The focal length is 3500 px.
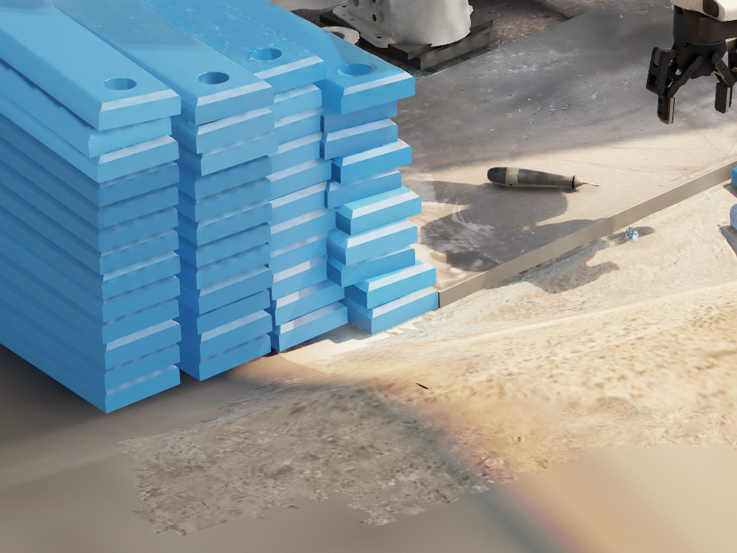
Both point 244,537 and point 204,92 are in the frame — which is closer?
point 244,537

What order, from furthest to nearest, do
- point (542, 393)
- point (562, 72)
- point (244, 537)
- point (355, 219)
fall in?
point (562, 72)
point (355, 219)
point (542, 393)
point (244, 537)

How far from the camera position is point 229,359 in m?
4.383

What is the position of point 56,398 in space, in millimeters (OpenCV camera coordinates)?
(-387, 152, 4345)

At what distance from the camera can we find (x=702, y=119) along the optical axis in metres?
4.932

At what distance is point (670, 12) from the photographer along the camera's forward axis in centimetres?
527.0

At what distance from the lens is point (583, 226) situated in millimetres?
4649

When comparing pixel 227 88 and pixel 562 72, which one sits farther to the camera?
pixel 562 72

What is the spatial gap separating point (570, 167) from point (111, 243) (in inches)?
33.32

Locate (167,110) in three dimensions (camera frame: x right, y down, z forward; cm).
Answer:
(-24.0, -19.9, 418.4)

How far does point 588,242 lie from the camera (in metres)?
4.660

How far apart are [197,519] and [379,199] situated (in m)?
0.685

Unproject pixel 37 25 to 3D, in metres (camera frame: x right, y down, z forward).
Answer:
(-0.413, -0.312, 4.353)

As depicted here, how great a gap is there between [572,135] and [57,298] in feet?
2.994

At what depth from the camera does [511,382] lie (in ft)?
13.598

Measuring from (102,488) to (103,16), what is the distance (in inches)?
29.06

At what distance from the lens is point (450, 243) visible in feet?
15.159

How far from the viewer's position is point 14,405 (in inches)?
170.69

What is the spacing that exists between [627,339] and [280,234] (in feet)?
1.534

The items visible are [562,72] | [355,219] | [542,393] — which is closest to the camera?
[542,393]

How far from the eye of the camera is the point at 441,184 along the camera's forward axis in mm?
4779

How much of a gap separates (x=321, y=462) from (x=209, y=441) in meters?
0.156

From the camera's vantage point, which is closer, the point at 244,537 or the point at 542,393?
the point at 244,537
